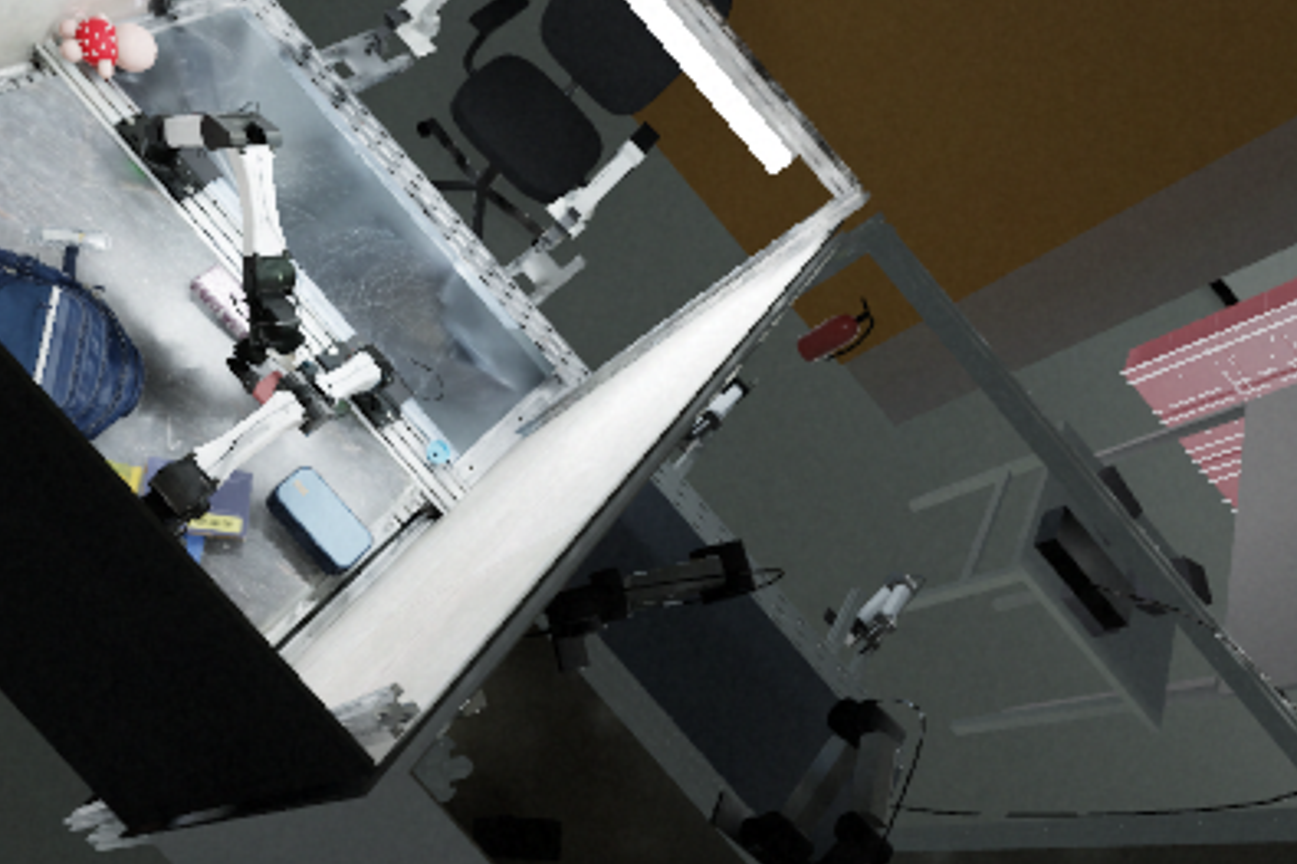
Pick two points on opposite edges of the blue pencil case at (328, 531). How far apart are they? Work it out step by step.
Real size ≈ 19.9 cm
Edges: (282, 479), (355, 561)
Size in the image = √((355 − 282)² + (561 − 479)²) = 110 px
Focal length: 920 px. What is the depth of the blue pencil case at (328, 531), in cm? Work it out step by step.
Distance from the camera = focal length × real size / size in the image = 920 × 19.9 / 110 = 166.4 cm
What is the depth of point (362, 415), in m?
1.898
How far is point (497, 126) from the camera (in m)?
2.882
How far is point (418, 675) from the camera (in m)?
0.855
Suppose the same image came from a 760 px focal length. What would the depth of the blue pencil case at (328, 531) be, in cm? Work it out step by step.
Distance from the camera = focal length × real size / size in the image = 760 × 19.9 / 110 = 137.5 cm
